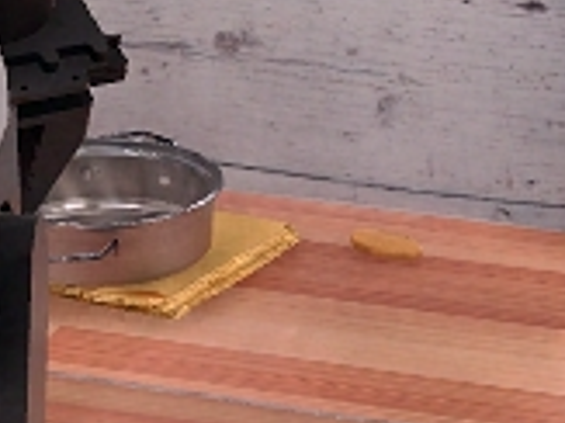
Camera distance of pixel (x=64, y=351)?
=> 69 centimetres
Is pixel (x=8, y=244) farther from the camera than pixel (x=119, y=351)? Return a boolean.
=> False
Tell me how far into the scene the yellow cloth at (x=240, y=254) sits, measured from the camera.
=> 77 centimetres
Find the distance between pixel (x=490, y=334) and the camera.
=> 72 centimetres
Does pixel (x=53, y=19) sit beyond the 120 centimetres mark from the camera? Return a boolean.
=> False
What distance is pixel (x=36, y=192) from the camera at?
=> 72 centimetres
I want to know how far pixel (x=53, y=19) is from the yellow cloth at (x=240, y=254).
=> 13 centimetres
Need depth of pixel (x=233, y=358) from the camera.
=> 69 centimetres
